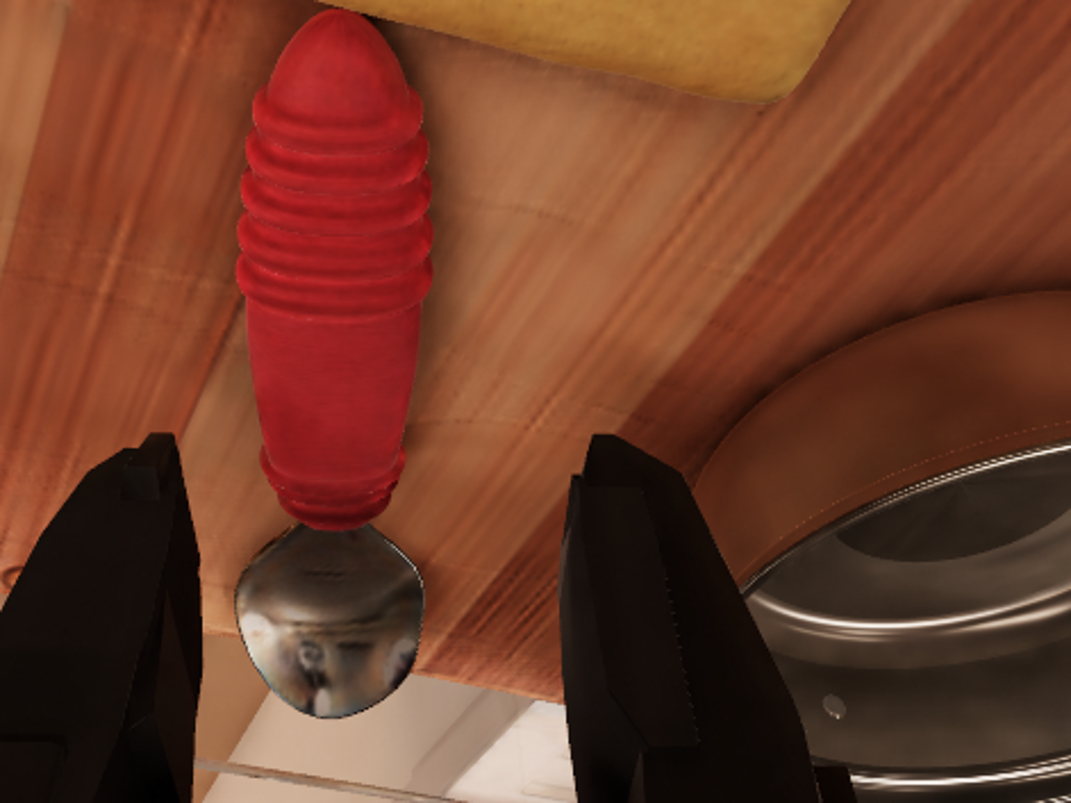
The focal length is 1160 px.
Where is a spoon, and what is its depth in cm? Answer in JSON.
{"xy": [321, 199], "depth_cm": 12.6}
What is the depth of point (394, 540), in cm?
19.0
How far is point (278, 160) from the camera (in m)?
0.12
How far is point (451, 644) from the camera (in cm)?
21.3
